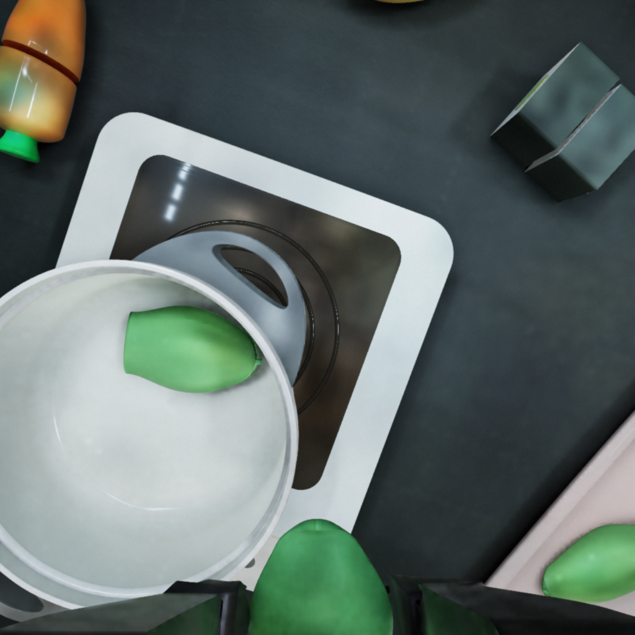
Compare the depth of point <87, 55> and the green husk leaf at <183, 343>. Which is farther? I'd go with point <87, 55>.
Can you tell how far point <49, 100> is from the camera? Roughly 22.6 cm.
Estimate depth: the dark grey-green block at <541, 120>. Close to 21.3 cm.
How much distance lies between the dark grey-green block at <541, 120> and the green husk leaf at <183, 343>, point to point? approx 16.6 cm
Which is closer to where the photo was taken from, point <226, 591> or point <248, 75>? Point <226, 591>, I think.
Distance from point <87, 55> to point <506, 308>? Somewhere around 22.9 cm.
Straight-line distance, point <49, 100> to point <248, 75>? Roughly 8.6 cm.
